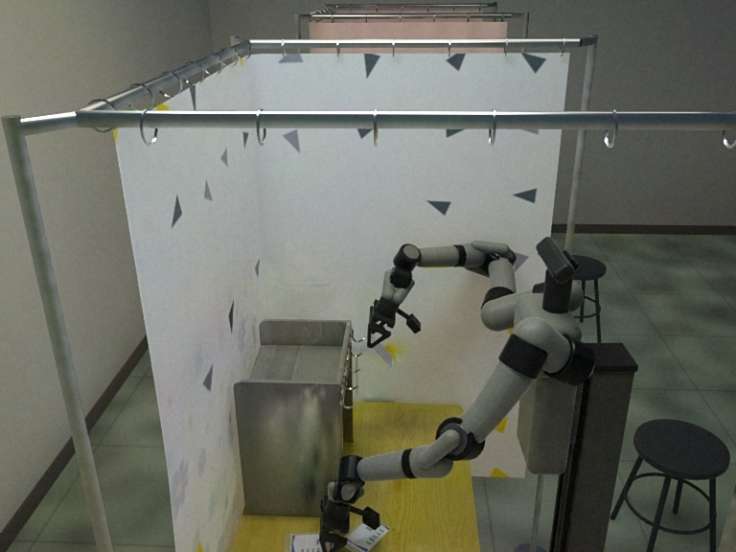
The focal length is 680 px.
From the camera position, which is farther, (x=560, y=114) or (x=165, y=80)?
(x=165, y=80)

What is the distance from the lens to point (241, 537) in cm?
171.9

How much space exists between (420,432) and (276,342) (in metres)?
0.540

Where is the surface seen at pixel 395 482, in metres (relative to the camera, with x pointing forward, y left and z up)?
(1.899, -0.076, -0.574)

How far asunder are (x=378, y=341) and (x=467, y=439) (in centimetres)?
53.0

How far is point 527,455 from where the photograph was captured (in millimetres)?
1644

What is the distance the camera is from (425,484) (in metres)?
1.890

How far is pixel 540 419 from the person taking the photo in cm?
157.2

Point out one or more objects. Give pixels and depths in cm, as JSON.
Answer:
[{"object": "stool", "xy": [664, 436], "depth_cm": 251.6}]

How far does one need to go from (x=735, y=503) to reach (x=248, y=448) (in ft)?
3.588

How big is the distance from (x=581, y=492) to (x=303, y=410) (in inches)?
28.37

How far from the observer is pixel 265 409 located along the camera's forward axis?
1.648m

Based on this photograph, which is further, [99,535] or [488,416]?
[488,416]

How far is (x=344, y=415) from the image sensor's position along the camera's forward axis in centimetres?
202.1

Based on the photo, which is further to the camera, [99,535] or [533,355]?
[533,355]

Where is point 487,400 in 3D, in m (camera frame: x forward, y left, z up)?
(1.379, -0.241, -0.251)

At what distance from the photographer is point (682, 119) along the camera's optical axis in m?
0.832

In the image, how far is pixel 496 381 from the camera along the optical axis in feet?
4.507
